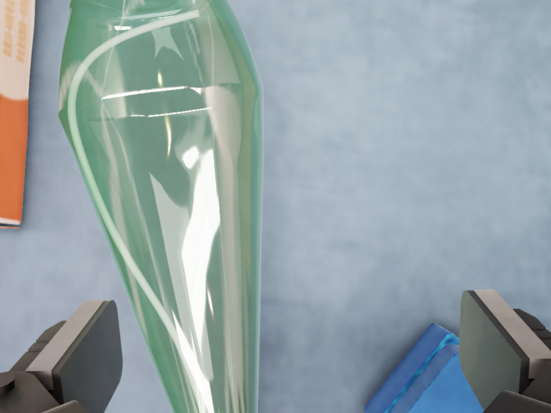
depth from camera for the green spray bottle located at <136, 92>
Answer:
24.7 cm
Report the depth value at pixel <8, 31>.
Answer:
32.6 cm
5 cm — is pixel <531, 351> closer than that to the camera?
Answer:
no
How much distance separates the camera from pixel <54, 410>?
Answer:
8.7 cm
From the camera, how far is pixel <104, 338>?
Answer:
13.6 cm
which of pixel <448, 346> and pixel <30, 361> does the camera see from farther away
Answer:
pixel <448, 346>
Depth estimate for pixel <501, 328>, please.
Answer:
12.0 cm
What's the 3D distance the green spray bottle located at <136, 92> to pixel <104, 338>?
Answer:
13.7 cm
